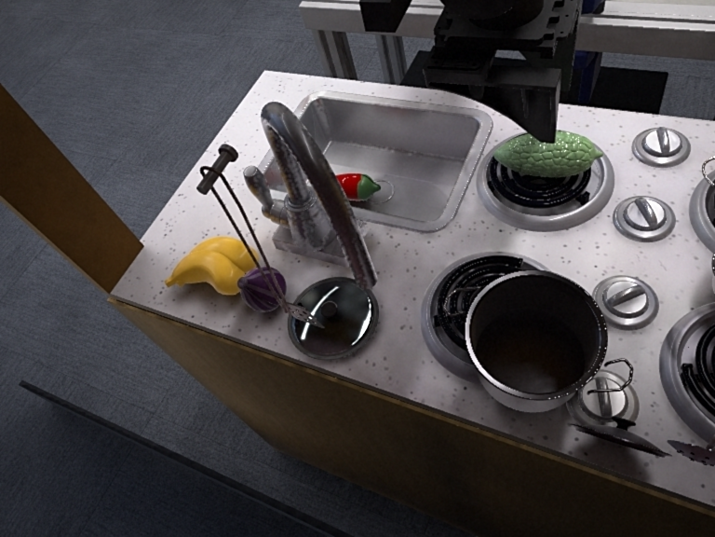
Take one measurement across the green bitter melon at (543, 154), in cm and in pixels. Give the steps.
True span ≈ 9.9 cm
Edges: (493, 154), (603, 154)
Apparent span = 603 - 493 = 110 px
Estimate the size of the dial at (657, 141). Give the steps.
True span ≈ 3.5 cm
Edges: (646, 135), (678, 152)
Apparent span = √((678 - 646)² + (152 - 135)²) = 36 px
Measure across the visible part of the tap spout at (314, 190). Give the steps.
True span ≈ 15.7 cm
Edges: (268, 103), (366, 288)
Apparent span = √((366 - 268)² + (288 - 103)²) = 209 px
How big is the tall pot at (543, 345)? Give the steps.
True span ≈ 9.7 cm
Edges: (504, 275), (568, 399)
Apparent span = √((568 - 504)² + (399 - 275)²) = 140 px
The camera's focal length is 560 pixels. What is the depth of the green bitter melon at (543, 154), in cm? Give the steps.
Depth = focal length × true span / apparent span = 560 × 9.9 / 110 = 50.4 cm
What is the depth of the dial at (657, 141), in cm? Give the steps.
Depth = focal length × true span / apparent span = 560 × 3.5 / 36 = 54.4 cm
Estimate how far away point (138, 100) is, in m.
1.820
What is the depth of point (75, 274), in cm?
144.4
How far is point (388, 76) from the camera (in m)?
1.127
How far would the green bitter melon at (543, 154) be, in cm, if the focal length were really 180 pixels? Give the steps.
Depth = focal length × true span / apparent span = 180 × 9.9 / 110 = 16.2 cm
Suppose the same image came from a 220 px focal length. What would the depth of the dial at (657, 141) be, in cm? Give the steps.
Depth = focal length × true span / apparent span = 220 × 3.5 / 36 = 21.4 cm
